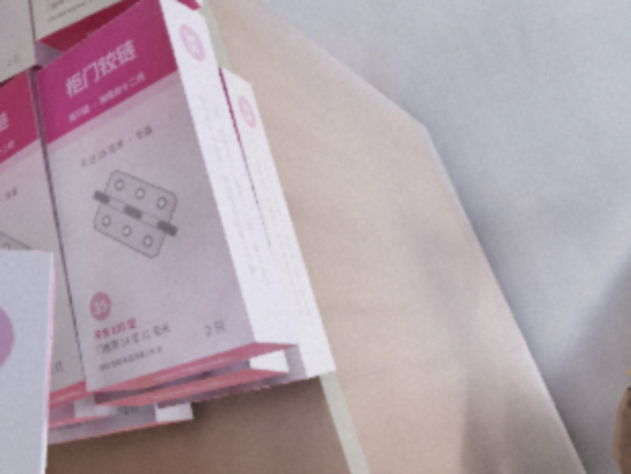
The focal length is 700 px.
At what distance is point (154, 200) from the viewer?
0.220 metres

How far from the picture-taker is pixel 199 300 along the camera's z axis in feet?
0.683

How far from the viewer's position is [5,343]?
128 mm

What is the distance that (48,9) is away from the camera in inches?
9.90

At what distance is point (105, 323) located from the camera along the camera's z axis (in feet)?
0.729

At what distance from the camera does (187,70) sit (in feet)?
0.748

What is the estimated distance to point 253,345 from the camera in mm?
204

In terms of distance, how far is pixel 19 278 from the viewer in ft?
0.427

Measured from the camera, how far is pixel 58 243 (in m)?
0.234
